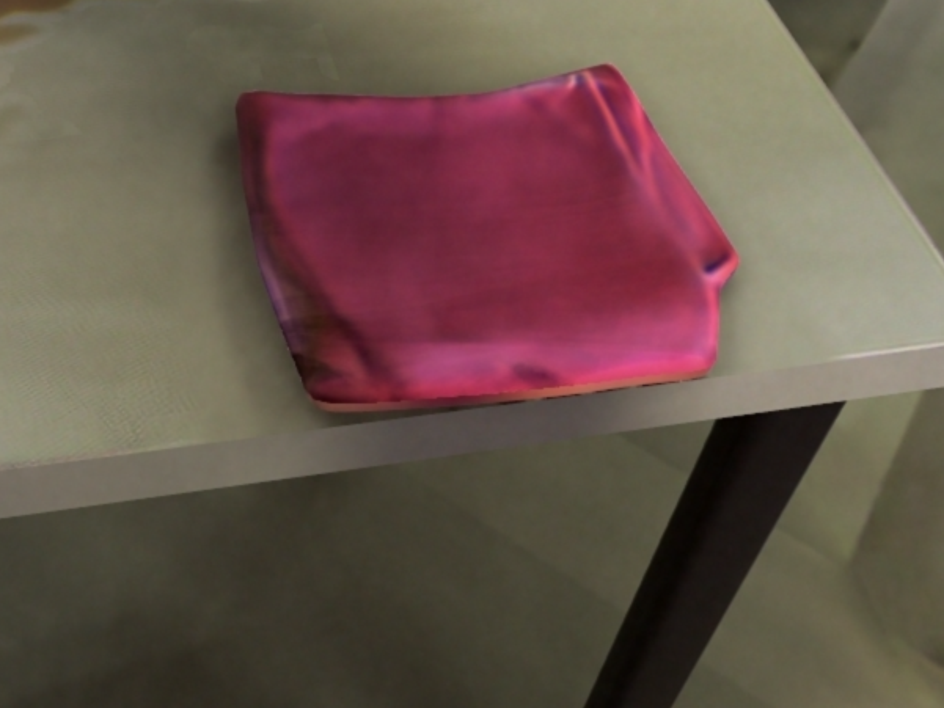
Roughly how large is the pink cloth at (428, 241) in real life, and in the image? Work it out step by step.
True size ≈ 16.5 cm
Endpoints: (256, 255), (717, 220)
Apparent size = √((717 - 256)² + (255 - 220)²) = 462 px
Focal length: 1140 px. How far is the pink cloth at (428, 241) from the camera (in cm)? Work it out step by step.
Distance = focal length · true size / apparent size = 1140 · 16.5 / 462 = 40.7 cm
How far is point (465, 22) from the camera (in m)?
0.502
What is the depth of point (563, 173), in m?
0.429
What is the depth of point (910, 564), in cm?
120.9
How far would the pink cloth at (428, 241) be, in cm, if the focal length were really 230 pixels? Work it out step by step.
Distance = focal length · true size / apparent size = 230 · 16.5 / 462 = 8.2 cm
